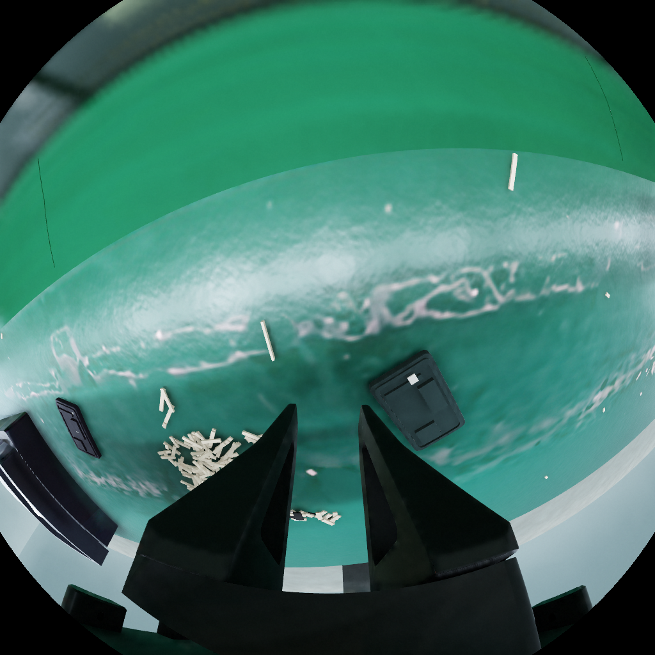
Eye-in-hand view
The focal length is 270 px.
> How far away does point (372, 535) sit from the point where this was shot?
Point (372, 535) sits about 7.1 cm away.
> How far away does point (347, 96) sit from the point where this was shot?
Point (347, 96) sits about 10.4 cm away.
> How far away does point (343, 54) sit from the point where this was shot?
Point (343, 54) sits about 9.2 cm away.
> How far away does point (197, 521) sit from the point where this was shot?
Point (197, 521) sits about 3.6 cm away.
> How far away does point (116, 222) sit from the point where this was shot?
Point (116, 222) sits about 12.3 cm away.
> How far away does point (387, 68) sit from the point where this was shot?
Point (387, 68) sits about 9.5 cm away.
